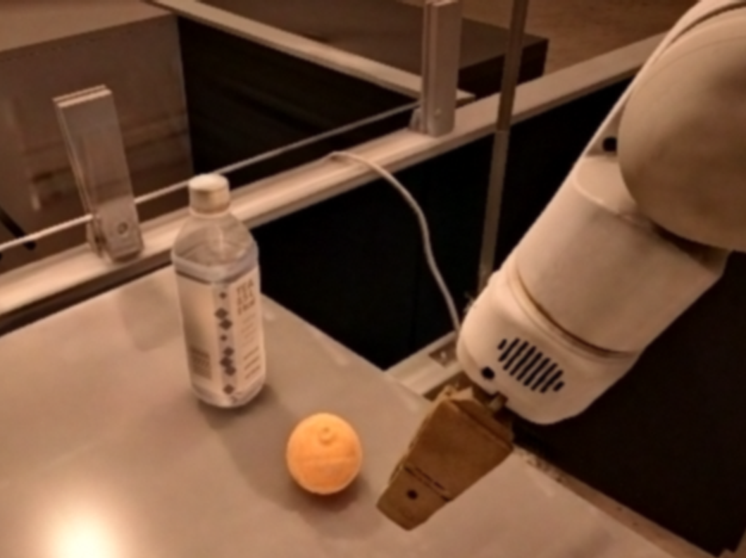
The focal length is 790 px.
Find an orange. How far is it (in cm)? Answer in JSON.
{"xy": [329, 448], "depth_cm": 57.5}
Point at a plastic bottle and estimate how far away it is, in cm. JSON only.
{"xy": [204, 271], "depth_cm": 59.6}
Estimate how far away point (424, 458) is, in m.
0.432
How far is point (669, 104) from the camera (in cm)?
27.2
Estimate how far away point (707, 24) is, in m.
0.293
